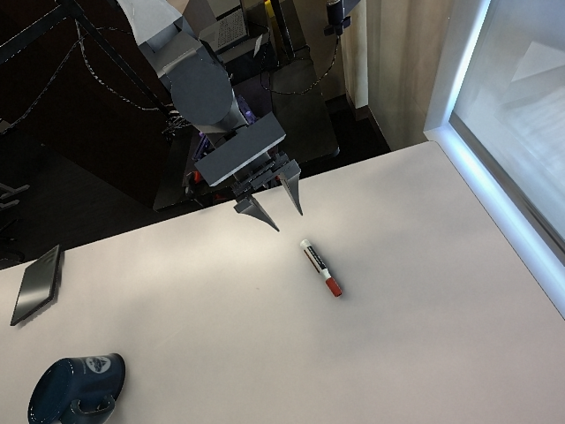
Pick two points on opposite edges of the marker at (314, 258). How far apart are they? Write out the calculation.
Actual size ~ 8.4 cm
Edges: (302, 240), (327, 278)
Size in pixels = sqrt((327 - 302)**2 + (278 - 240)**2) = 45 px
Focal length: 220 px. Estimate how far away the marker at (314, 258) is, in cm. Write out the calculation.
Depth = focal length * actual size / size in pixels = 220 * 8.4 / 45 = 41.1 cm
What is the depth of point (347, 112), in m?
1.83
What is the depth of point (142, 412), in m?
0.39
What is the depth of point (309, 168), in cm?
166.7
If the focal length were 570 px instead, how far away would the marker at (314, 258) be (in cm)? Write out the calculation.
Depth = focal length * actual size / size in pixels = 570 * 8.4 / 45 = 106.4 cm
